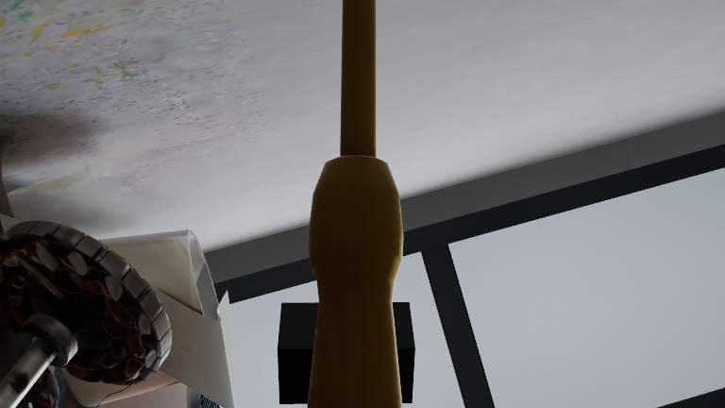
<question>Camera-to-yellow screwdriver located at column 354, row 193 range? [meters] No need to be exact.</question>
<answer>0.15</answer>
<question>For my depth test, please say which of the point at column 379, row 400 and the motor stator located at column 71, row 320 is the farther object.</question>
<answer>motor stator located at column 71, row 320</answer>
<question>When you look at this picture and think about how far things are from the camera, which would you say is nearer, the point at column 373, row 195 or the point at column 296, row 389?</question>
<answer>point at column 373, row 195</answer>
